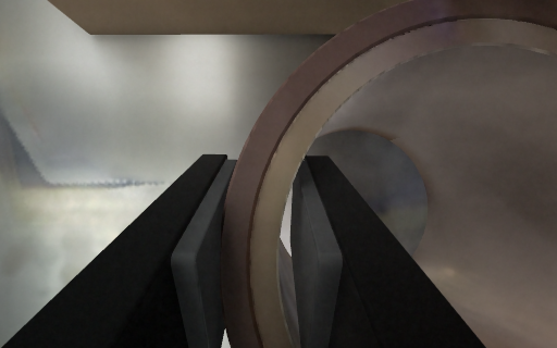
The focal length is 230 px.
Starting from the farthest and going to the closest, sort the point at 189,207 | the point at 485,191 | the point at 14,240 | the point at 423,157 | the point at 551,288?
the point at 14,240 → the point at 423,157 → the point at 485,191 → the point at 551,288 → the point at 189,207

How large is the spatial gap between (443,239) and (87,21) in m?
0.239

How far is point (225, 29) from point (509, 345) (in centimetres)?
20.1

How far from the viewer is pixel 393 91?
64 mm

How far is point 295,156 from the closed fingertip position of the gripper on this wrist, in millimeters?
28

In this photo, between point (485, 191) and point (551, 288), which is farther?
point (485, 191)

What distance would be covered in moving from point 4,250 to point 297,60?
0.239m

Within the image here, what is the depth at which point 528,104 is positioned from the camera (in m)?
0.056

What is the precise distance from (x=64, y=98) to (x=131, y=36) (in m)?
0.063

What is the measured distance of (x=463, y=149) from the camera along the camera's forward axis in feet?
0.278

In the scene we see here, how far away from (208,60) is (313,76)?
0.482 feet

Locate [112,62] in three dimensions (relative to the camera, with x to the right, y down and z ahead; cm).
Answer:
(-11.6, -7.8, 15.9)

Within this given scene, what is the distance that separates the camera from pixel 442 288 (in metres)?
0.091

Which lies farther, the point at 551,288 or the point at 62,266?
the point at 62,266

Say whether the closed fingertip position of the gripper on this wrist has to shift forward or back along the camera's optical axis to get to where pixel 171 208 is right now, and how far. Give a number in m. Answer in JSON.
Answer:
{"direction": "back", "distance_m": 0.030}

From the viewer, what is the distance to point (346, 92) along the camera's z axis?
4.1 centimetres

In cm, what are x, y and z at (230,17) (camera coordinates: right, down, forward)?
(-3.1, -10.0, 14.5)

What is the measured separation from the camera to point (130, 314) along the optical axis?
2.0 centimetres

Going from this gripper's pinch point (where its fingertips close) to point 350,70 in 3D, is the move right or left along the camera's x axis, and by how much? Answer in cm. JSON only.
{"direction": "right", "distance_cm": 1.7}

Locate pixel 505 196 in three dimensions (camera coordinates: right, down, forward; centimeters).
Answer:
(7.8, 0.8, 7.8)

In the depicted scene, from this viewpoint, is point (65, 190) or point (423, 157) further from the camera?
point (65, 190)

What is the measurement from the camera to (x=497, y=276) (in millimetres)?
77

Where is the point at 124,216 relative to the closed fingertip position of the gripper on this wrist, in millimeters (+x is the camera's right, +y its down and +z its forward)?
(-102, 21, 90)

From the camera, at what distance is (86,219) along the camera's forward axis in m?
0.155

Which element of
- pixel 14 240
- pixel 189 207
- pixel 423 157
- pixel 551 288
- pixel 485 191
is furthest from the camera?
pixel 14 240

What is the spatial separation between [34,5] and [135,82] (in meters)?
0.088

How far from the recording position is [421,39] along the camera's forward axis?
1.65 inches
